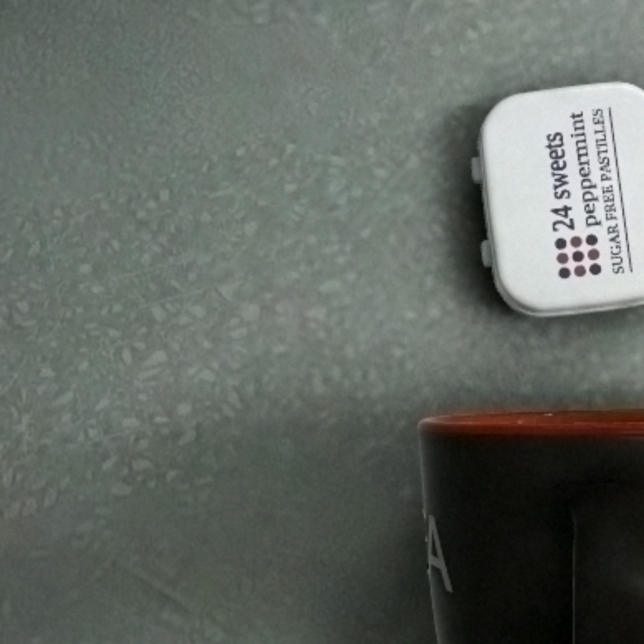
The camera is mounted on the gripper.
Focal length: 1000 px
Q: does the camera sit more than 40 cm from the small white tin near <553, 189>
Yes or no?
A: no
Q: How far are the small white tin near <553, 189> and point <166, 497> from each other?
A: 13.2 cm
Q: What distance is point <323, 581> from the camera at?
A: 26.5 cm
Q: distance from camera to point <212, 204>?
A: 29.2 cm
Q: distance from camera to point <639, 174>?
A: 26.1 cm
